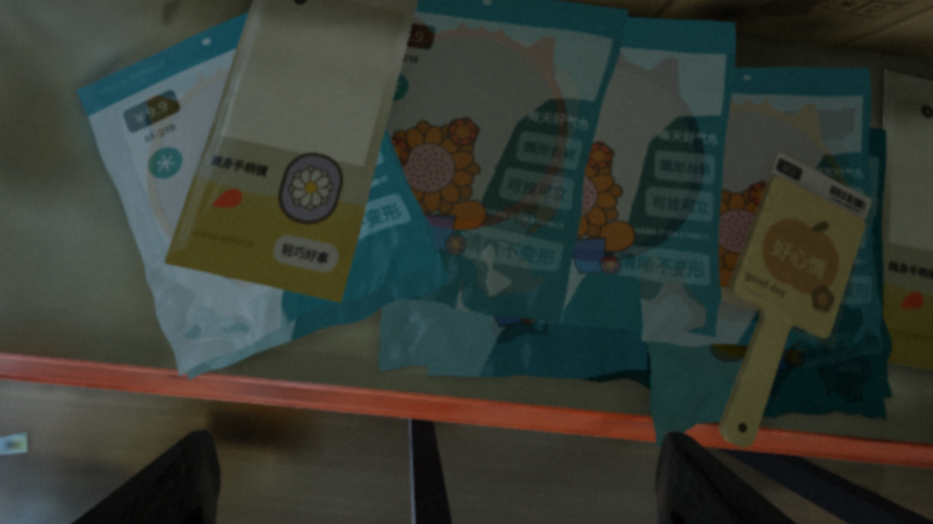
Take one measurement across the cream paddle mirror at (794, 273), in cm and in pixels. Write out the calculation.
True size ≈ 19.9 cm
Opposite edges: (732, 443), (832, 174)
Size in pixels = √((832 − 732)² + (443 − 174)²) = 287 px
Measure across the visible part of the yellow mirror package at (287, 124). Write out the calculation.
True size ≈ 11.5 cm
Opposite edges: (217, 107), (379, 148)
Size in pixels = √((379 − 217)² + (148 − 107)²) = 167 px
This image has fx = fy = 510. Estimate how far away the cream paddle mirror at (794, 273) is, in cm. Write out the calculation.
Depth = focal length × true size ÷ size in pixels = 510 × 19.9 ÷ 287 = 35.4 cm
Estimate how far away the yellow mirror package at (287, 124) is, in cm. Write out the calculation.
Depth = focal length × true size ÷ size in pixels = 510 × 11.5 ÷ 167 = 35.1 cm
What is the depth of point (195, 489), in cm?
8.6
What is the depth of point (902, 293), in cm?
37.8
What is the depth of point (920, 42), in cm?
38.2
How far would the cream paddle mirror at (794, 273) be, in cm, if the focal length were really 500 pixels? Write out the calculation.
Depth = focal length × true size ÷ size in pixels = 500 × 19.9 ÷ 287 = 34.7 cm
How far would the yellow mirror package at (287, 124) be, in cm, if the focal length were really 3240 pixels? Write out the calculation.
Depth = focal length × true size ÷ size in pixels = 3240 × 11.5 ÷ 167 = 223.1 cm
